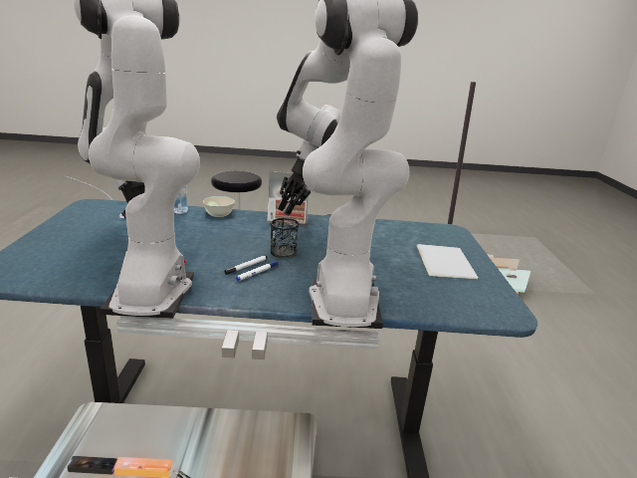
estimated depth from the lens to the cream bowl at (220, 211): 1.6 meters
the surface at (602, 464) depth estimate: 1.7 meters
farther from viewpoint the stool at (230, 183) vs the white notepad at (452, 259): the stool
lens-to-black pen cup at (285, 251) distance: 1.4 meters
